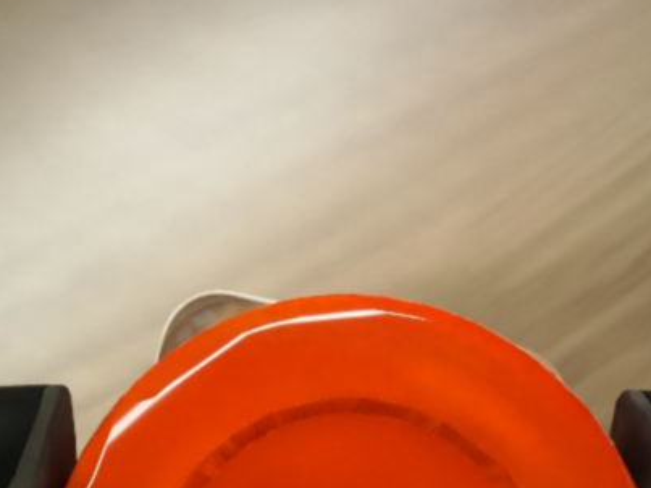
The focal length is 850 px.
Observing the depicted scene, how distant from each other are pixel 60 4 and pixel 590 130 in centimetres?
13.0

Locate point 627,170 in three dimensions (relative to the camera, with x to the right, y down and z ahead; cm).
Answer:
(7.1, -1.7, 20.5)

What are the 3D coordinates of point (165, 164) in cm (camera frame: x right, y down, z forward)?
(-3.8, -1.9, 19.7)

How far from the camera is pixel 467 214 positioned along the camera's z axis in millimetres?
201

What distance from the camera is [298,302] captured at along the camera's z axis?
0.06m

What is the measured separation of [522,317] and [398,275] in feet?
0.10

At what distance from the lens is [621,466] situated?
0.06 m

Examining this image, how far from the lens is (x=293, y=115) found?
0.659ft

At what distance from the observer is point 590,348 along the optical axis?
0.20m

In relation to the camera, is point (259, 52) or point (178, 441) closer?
point (178, 441)

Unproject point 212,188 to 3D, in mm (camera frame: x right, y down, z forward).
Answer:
(-27, -13, 198)

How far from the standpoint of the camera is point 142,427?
60mm

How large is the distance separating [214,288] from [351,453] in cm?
13.7

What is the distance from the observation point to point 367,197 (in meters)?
0.20

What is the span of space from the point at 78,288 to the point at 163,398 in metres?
0.14

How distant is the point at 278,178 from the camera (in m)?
0.20

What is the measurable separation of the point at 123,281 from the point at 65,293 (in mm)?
14

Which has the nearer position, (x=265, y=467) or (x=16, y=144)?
(x=265, y=467)

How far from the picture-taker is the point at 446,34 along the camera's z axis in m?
0.21

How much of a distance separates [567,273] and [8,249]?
0.13 m

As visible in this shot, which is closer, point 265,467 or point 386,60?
point 265,467
